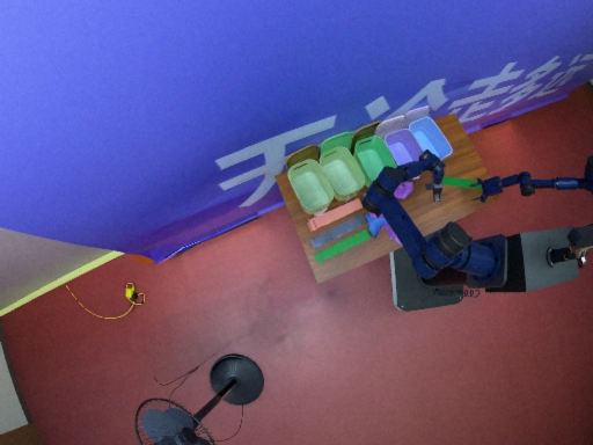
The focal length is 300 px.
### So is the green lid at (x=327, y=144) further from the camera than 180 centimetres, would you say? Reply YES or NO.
NO.

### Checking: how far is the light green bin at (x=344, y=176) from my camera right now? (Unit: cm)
153 centimetres.

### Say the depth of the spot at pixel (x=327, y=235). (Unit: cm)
146 centimetres.

